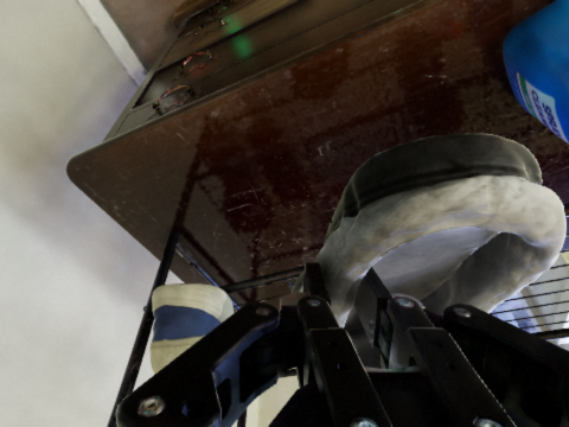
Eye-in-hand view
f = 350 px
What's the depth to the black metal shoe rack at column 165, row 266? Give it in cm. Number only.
53.4
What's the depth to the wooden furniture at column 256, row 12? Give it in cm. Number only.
68.1
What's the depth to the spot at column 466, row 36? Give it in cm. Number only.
36.8
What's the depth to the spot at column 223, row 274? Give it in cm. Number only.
67.4
